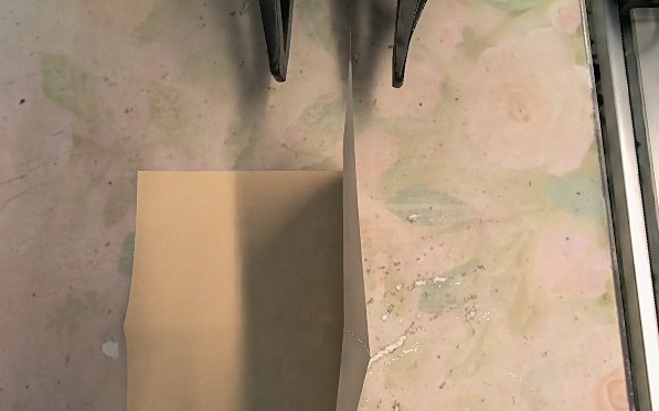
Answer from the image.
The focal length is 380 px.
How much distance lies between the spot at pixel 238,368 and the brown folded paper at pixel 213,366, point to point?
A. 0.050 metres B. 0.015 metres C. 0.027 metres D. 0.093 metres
B. 0.015 metres
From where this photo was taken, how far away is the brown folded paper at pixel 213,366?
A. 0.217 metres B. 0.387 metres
A. 0.217 metres
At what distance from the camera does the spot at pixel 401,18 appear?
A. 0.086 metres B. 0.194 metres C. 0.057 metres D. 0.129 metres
B. 0.194 metres
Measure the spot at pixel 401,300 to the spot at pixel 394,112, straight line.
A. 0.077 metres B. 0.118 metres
B. 0.118 metres
